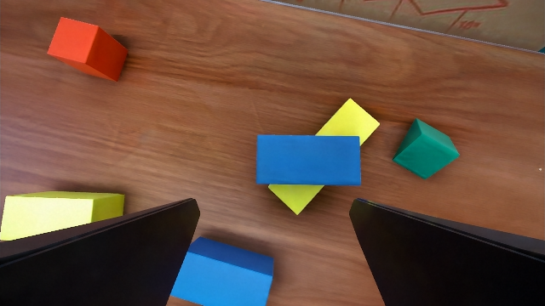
Q1. Kindly provide the distance between the red cube seen at (94,58) and the blue arch block seen at (321,161). Use centimetres. Use a full sentence.
A1. The straight-line distance between the red cube seen at (94,58) and the blue arch block seen at (321,161) is 17.6 centimetres.

Q2. is point (543,32) nearer to camera compared to the blue arch block seen at (321,161)
Yes or no?
A2. No

Q3. Say the depth of the green triangular block seen at (430,151). Use centimetres. Use a full sentence.
A3. The green triangular block seen at (430,151) lies at roughly 14.3 centimetres from the camera.

Q4. Estimate the real-world distance between the green triangular block seen at (430,151) and point (543,32). Use centimetres. Use a full sentence.
A4. Going straight from the green triangular block seen at (430,151) to point (543,32) covers 15.4 centimetres.

Q5. Estimate how far point (65,137) lies from point (83,18) in the physical scene. Use centimetres. Tell me briefly.
A5. The straight-line distance between point (83,18) and point (65,137) is 10.6 centimetres.

Q6. Tell me how far into the scene the red cube seen at (94,58) sits, measured from the camera. Use centimetres. Use a full sentence.
A6. From where the picture was taken, the red cube seen at (94,58) is about 14.6 centimetres away.

